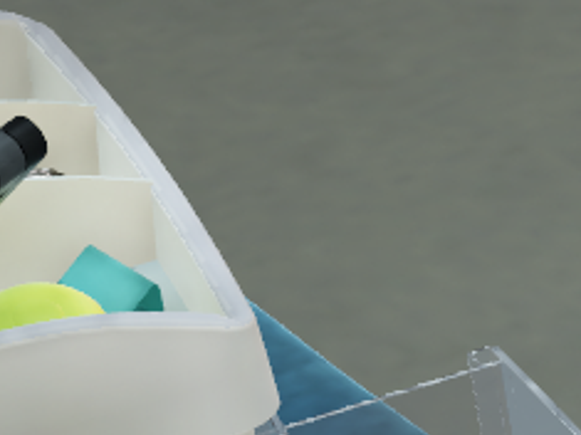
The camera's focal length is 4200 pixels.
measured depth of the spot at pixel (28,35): 1.22m.
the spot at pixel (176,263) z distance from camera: 1.12m.
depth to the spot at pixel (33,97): 1.23m.
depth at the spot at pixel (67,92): 1.20m.
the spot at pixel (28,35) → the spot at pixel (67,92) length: 0.03m.
